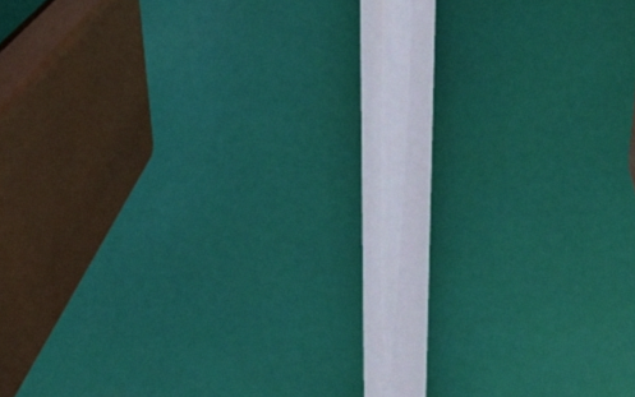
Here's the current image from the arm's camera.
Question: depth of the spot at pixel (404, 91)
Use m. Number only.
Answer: 0.118

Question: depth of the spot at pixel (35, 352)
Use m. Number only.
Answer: 0.063

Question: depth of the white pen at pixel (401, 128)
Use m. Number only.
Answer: 0.120

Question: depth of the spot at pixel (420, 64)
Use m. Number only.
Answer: 0.117

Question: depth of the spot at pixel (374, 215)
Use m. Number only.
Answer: 0.126

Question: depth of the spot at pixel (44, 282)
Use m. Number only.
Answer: 0.064

